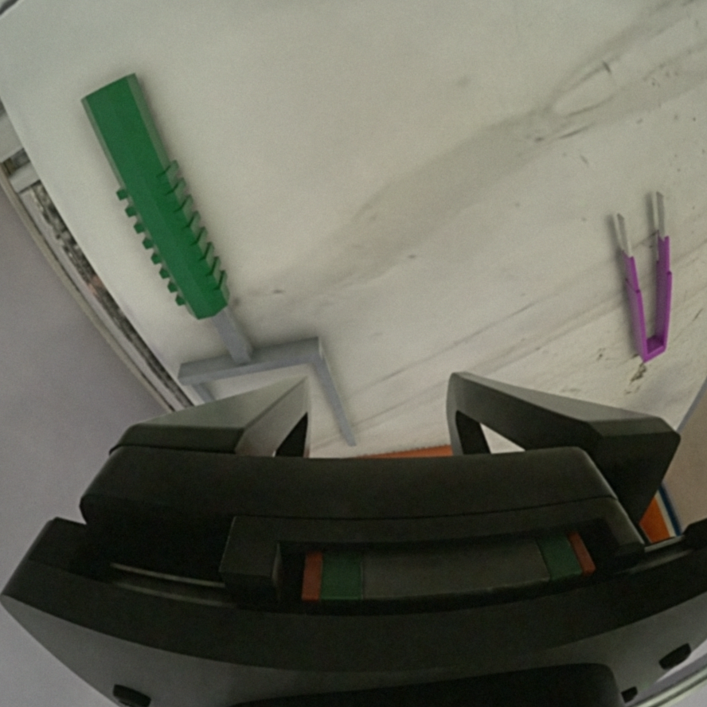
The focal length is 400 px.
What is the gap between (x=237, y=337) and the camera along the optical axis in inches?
7.77

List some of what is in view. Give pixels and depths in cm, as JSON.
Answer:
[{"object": "fork", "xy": [146, 178], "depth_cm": 12.0}, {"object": "tweezers", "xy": [648, 346], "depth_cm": 24.3}]

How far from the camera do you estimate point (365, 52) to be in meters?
0.113

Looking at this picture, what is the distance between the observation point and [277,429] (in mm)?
78

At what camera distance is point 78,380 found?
0.724ft

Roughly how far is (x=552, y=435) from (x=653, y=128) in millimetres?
174

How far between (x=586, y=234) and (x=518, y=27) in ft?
0.364

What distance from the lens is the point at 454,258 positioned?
0.184 metres

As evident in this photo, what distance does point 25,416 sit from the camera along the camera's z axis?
0.167 metres

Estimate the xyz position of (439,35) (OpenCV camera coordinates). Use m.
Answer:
(0.030, -0.112, 0.108)

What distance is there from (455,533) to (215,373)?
194mm

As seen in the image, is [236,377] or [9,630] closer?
[9,630]

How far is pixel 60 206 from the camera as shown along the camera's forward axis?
0.138m

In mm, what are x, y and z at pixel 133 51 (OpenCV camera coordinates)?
(-79, -106, 99)

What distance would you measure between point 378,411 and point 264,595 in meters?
0.242

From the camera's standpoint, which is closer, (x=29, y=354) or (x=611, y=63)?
(x=611, y=63)

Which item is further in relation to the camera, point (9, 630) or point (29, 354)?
point (29, 354)

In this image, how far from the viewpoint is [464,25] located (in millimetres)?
105
